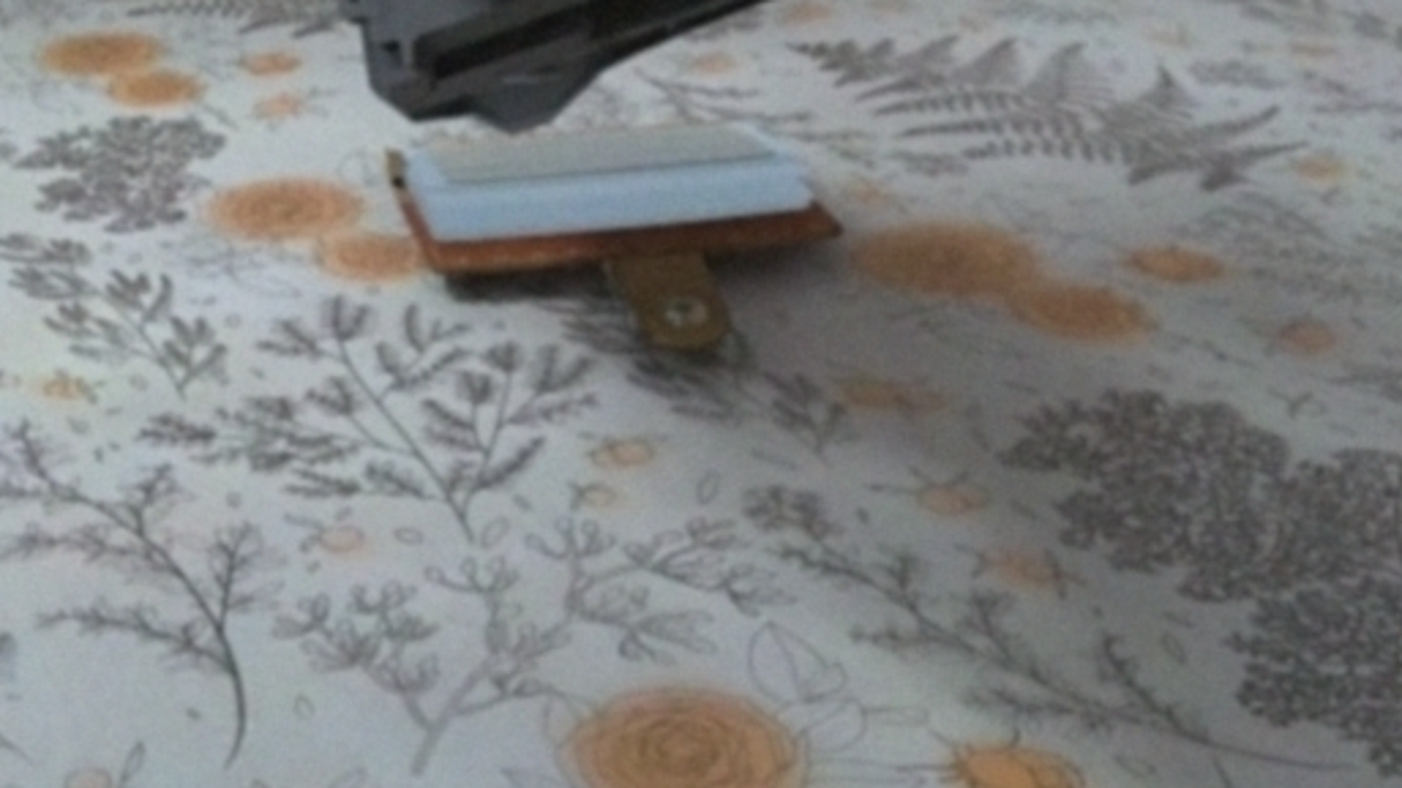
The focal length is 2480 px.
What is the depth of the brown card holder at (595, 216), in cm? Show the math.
Real span ≈ 10.4 cm
Edges: (423, 257), (842, 225)
Apparent span = √((842 - 423)² + (257 - 225)²) = 420 px
Distance from the camera = focal length × real span / apparent span = 2480 × 10.4 / 420 = 61.4 cm
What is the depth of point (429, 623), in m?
0.47
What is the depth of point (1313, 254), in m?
0.61
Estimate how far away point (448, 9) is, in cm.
51.4
